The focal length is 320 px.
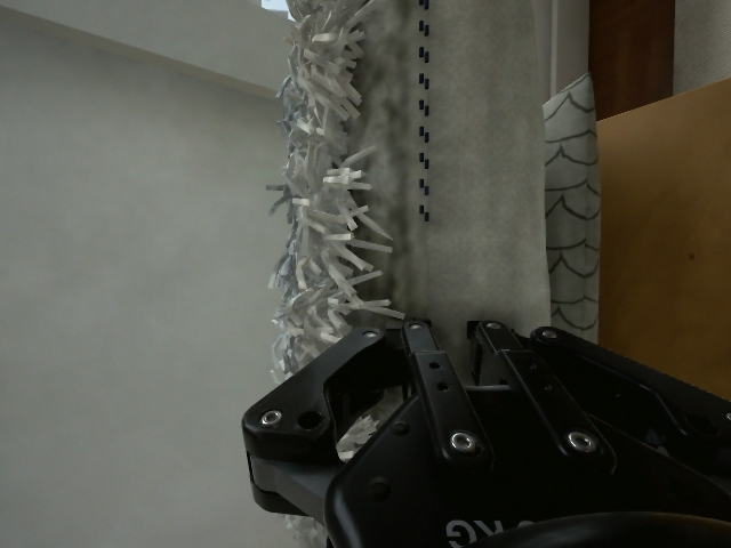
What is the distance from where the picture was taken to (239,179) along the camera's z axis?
506 mm

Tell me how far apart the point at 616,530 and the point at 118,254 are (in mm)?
530

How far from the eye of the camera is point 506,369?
3.74 inches

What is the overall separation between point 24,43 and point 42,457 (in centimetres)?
49.0

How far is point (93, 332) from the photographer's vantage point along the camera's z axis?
414 millimetres

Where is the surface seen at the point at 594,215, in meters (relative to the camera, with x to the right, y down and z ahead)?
(0.203, -0.052, 0.286)

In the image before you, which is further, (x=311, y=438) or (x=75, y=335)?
(x=75, y=335)

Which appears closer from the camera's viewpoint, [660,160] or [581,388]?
[581,388]

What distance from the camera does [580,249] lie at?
0.28 meters

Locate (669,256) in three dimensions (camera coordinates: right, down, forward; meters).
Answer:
(0.305, -0.018, 0.324)

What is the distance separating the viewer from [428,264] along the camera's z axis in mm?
133

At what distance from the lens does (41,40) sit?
1.258ft

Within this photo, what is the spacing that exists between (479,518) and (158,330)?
50.1 centimetres

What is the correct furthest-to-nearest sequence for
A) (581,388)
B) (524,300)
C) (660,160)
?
(660,160) > (524,300) > (581,388)

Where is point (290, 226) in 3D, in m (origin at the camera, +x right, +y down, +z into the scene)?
(-0.128, -0.081, 0.552)

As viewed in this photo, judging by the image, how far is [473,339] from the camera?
0.422 ft

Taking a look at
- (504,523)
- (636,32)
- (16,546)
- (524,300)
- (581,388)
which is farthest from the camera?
(636,32)

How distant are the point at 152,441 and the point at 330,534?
1.702 feet

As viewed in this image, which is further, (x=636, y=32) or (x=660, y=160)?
(x=636, y=32)

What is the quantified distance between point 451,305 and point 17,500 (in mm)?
568

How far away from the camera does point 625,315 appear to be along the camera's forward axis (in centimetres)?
35.4

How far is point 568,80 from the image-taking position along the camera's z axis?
1.01m

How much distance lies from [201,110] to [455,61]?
47.4 cm
